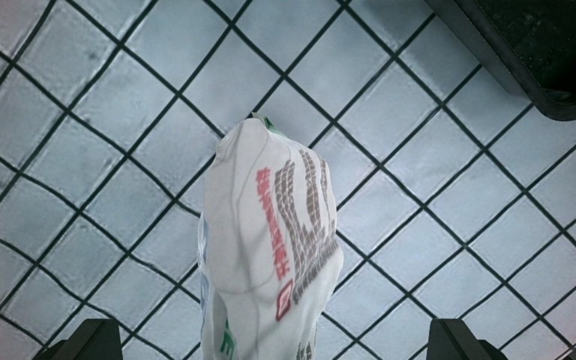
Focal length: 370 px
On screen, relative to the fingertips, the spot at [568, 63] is higher.
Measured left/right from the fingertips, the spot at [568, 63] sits 0.155 m to the right.
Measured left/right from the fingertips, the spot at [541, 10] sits 0.136 m to the right.
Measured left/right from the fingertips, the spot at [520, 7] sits 0.124 m to the right.
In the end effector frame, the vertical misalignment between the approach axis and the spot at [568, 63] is 0.080 m up.
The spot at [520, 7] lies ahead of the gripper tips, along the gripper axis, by 0.115 m.
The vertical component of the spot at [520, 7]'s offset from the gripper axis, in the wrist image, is 0.108 m up.
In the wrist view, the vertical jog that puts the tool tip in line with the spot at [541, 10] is 0.106 m up.
